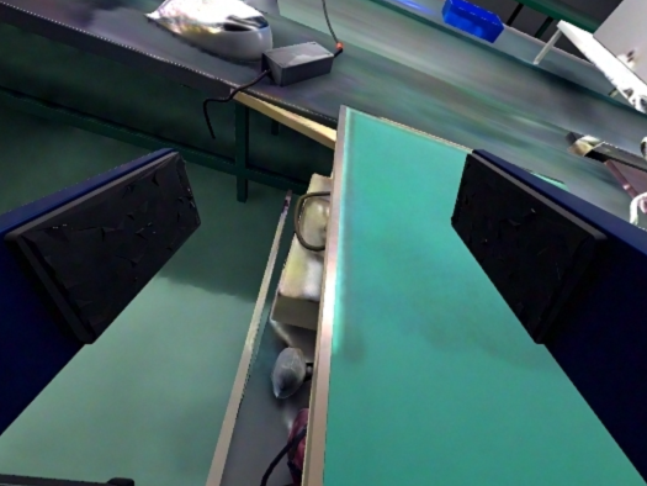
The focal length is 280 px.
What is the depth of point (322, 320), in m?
0.257
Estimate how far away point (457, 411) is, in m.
0.245
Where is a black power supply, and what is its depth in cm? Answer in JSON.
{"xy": [308, 67], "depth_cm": 55.0}
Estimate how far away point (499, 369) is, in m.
0.279
